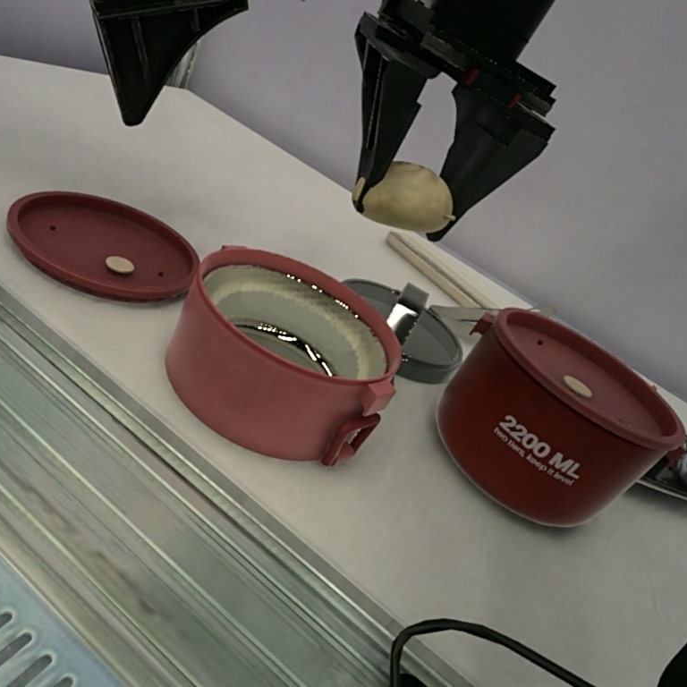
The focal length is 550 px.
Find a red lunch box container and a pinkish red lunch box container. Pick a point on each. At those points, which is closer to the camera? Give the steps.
Red lunch box container: pixel (487, 431), depth ≈ 37.7 cm
Pinkish red lunch box container: pixel (309, 370), depth ≈ 29.9 cm
Compare the depths: 29.9 < 37.7
Closer to the camera: pinkish red lunch box container
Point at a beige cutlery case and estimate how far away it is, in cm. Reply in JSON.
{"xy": [415, 250], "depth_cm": 76.4}
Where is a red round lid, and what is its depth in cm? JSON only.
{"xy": [74, 228], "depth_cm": 44.6}
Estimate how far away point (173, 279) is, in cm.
44.9
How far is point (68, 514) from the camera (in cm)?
24.4
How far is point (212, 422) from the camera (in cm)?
32.6
